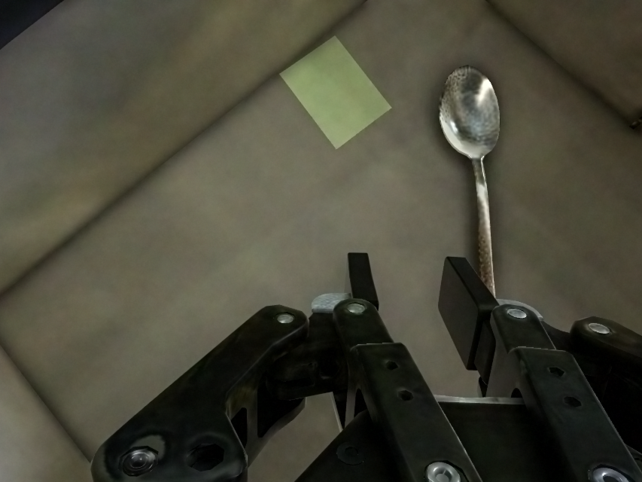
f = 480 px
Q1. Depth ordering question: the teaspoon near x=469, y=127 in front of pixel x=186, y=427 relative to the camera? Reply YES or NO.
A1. NO

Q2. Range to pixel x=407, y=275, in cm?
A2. about 22.8 cm

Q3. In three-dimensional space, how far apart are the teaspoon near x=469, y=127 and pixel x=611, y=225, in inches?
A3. about 3.3 in

